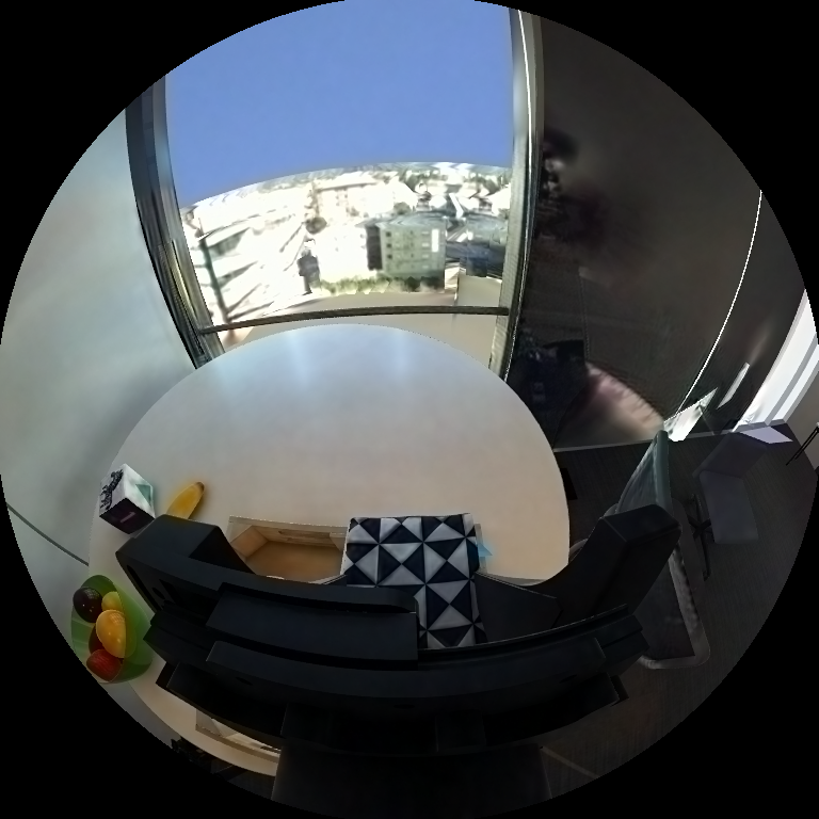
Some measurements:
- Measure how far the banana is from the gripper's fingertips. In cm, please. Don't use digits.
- Thirty-nine centimetres.
